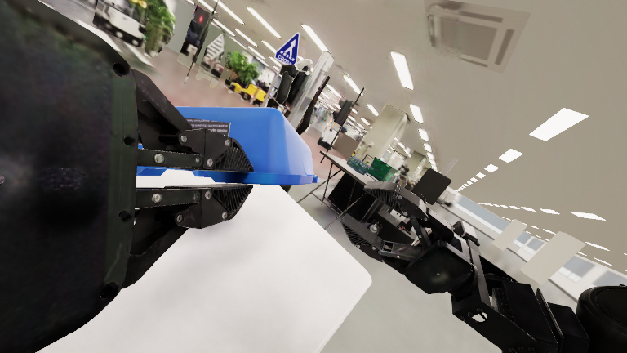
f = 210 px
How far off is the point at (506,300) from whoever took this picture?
about 267 millimetres
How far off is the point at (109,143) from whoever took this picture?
about 61 millimetres
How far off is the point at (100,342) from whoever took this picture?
about 195 millimetres
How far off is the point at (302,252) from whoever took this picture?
about 490 millimetres
